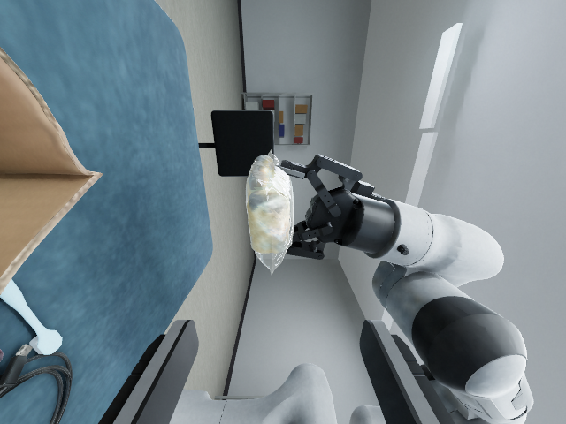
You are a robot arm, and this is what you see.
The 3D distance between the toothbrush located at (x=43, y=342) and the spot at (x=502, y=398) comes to 0.525 m.
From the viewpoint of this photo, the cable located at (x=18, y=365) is 0.191 m away.
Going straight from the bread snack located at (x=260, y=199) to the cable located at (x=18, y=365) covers 0.301 m.
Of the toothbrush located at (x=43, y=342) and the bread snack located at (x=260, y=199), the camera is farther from the toothbrush.
